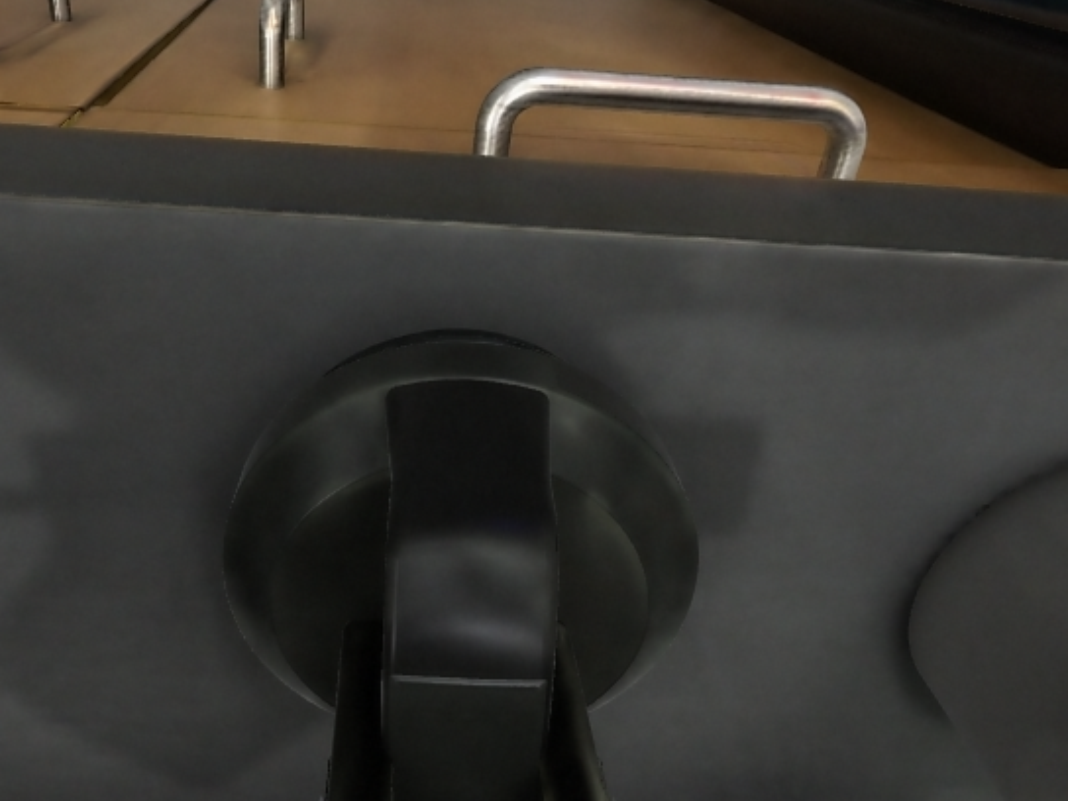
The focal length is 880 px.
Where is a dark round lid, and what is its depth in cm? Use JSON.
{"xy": [466, 533], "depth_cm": 9.6}
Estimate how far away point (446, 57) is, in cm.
41.1
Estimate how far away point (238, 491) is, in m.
0.132
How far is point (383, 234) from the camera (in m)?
0.142
